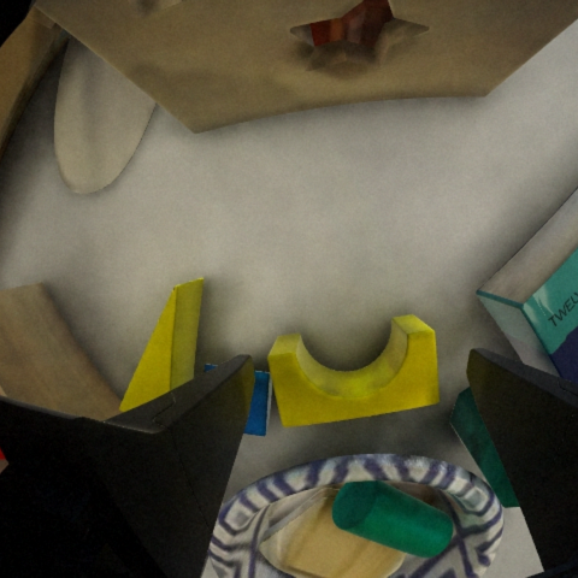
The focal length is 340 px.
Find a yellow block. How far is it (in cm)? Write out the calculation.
Position in the image: (402, 364)
Opposite edges: (273, 384), (437, 357)
Size in the image = √((437 - 273)² + (384 - 357)²) = 166 px
Actual size ≈ 6.0 cm
Distance = focal length · actual size / size in the image = 340 · 6.0 / 166 = 12.3 cm
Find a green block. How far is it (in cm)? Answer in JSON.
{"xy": [391, 525], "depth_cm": 12.2}
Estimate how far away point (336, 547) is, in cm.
14.9
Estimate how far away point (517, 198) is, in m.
0.140
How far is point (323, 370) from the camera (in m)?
0.141
